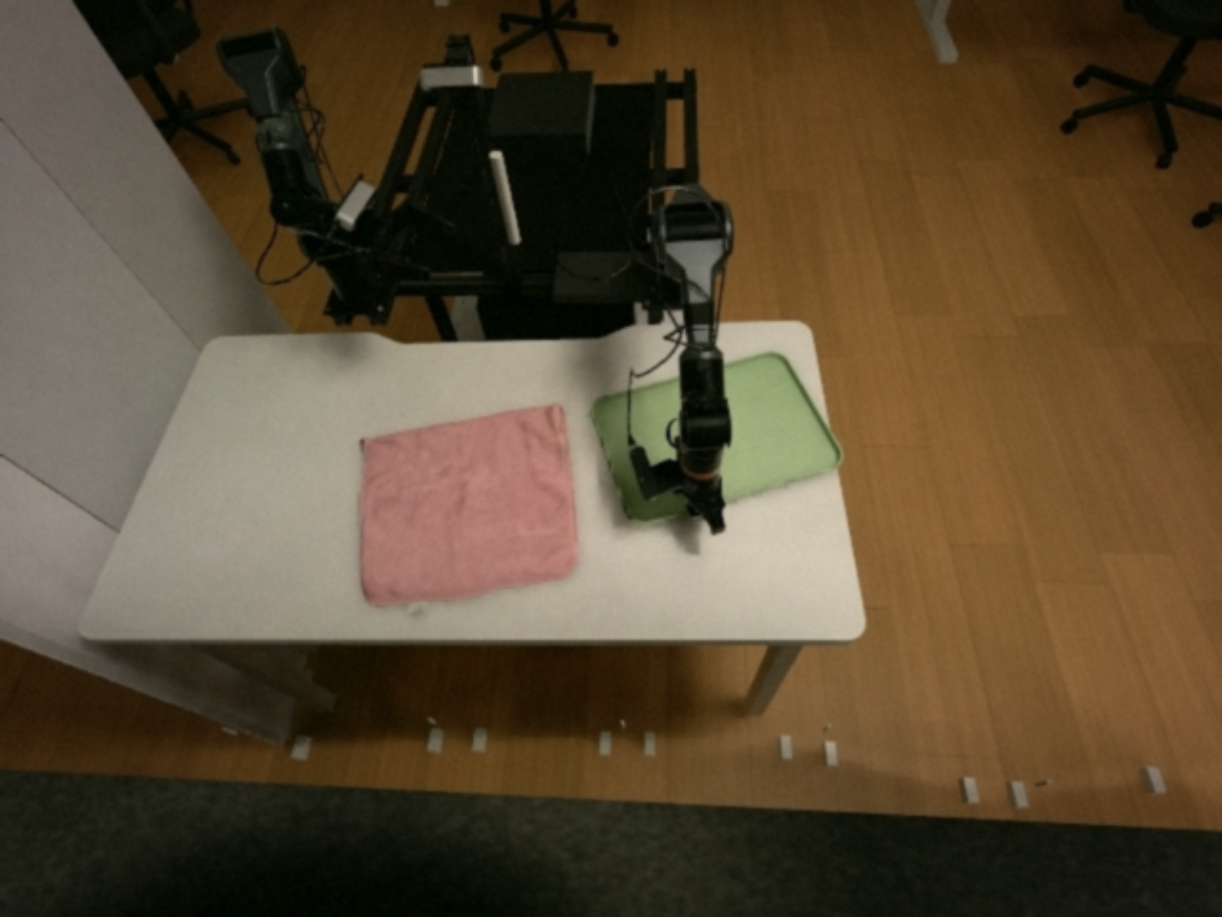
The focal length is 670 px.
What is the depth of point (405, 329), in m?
2.374
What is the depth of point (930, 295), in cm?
231.1
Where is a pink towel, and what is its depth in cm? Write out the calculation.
Position in the image: (424, 491)
Edges: (360, 531), (574, 491)
Apparent size = √((574 − 360)² + (531 − 491)²) = 218 px
Actual size ≈ 34.4 cm
Distance from the camera = focal length × actual size ÷ apparent size = 670 × 34.4 ÷ 218 = 105.7 cm
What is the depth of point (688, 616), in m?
0.986
